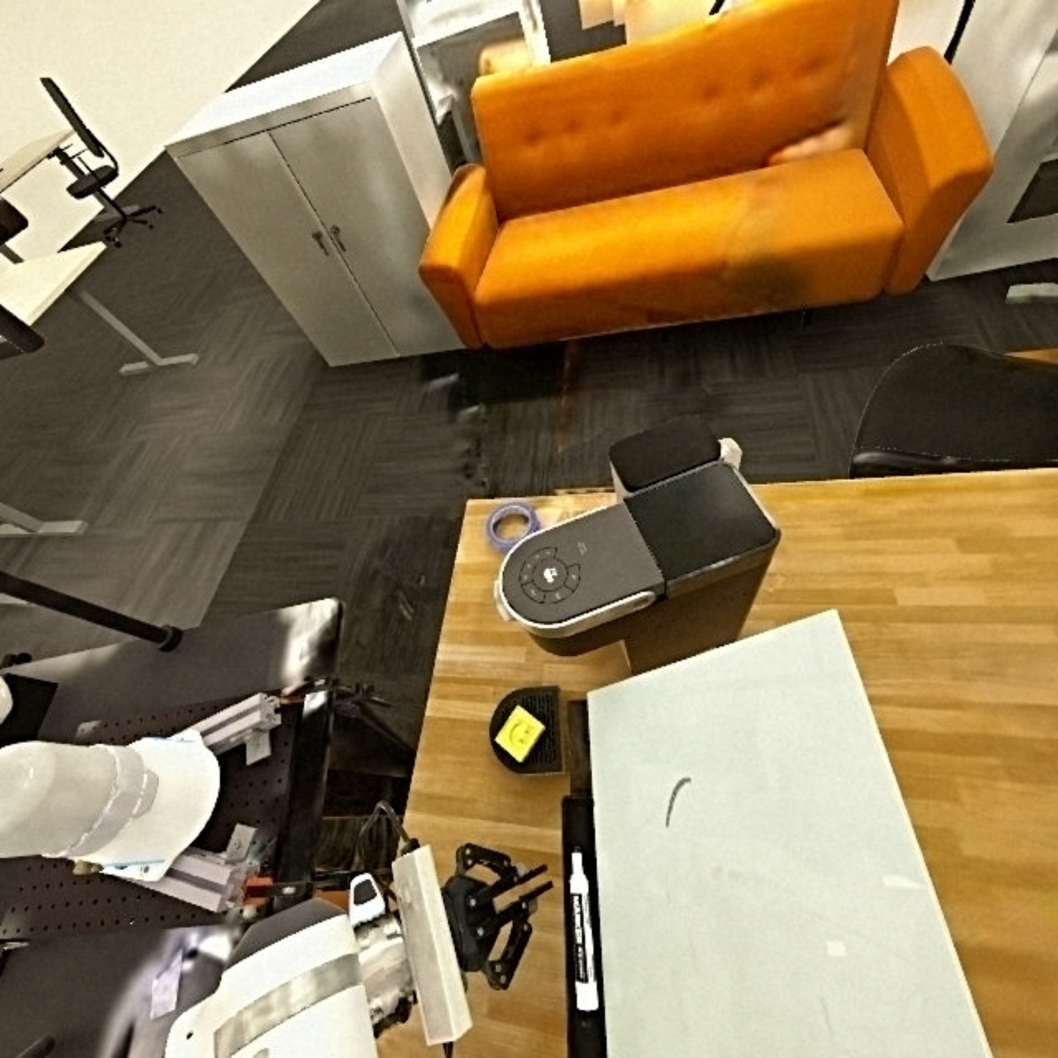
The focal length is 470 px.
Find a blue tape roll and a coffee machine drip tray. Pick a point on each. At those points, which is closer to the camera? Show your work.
Blue tape roll: at (518, 508), depth ~ 92.3 cm
Coffee machine drip tray: at (546, 752), depth ~ 68.0 cm
Comparison: 68.0 < 92.3
Answer: coffee machine drip tray
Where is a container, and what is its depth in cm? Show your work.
Position in the image: (685, 440)
Opposite edges: (615, 470), (712, 433)
Apparent size = sqrt((712 - 615)**2 + (470 - 433)**2) = 104 px
Real size ~ 12.1 cm
Distance = focal length * real size / apparent size = 470 * 12.1 / 104 = 54.7 cm
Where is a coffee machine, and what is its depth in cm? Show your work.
Position in the image: (698, 548)
Opposite edges: (525, 629), (780, 527)
Apparent size = sqrt((780 - 525)**2 + (629 - 527)**2) = 275 px
Real size ~ 27.9 cm
Distance = focal length * real size / apparent size = 470 * 27.9 / 275 = 47.7 cm
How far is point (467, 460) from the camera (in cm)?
206.8
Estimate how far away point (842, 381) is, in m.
1.790
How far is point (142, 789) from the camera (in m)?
0.582
